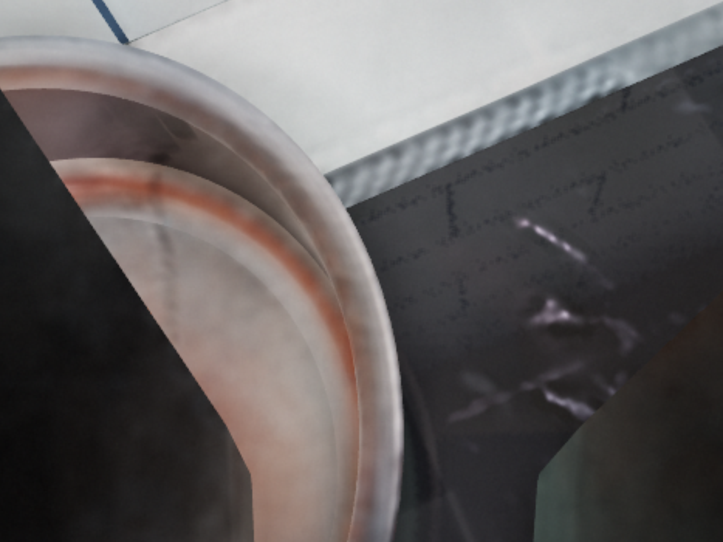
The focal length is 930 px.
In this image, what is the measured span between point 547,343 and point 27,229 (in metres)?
0.094

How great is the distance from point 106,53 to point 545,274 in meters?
0.061

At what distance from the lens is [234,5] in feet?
0.486

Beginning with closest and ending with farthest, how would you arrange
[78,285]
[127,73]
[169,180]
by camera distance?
[78,285] → [127,73] → [169,180]

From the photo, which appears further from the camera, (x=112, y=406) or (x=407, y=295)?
(x=407, y=295)

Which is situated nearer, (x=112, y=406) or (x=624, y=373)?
(x=112, y=406)

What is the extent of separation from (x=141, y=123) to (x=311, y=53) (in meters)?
0.036

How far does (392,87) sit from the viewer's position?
0.457 ft

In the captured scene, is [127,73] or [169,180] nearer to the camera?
[127,73]

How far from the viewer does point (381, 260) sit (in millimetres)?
126

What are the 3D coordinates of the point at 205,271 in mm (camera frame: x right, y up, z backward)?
(-21, 0, -128)

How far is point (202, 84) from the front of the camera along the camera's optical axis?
105mm

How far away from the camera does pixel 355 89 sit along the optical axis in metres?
0.140

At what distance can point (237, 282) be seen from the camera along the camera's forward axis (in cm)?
12.7

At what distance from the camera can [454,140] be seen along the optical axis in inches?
5.11

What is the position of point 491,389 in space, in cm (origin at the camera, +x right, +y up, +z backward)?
(1.6, -1.5, -11.8)

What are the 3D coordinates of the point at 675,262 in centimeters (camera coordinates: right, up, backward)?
(4.0, 0.1, -12.0)

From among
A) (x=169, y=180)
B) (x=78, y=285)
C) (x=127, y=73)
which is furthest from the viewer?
(x=169, y=180)

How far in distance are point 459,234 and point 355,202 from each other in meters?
0.015

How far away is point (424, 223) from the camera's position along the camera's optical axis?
0.127 meters

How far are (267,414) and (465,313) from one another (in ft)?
0.094

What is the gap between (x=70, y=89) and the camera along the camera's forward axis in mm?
113

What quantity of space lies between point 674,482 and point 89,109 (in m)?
0.089
